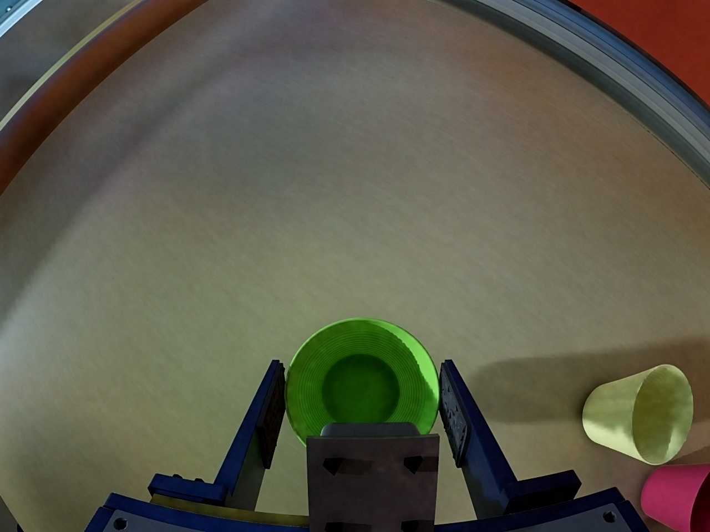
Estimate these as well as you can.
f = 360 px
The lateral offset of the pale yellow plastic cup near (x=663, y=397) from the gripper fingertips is 26 centimeters to the right.
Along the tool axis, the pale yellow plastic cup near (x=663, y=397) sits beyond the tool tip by 2 centimeters.
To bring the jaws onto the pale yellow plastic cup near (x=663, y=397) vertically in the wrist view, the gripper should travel 6 centimeters down.
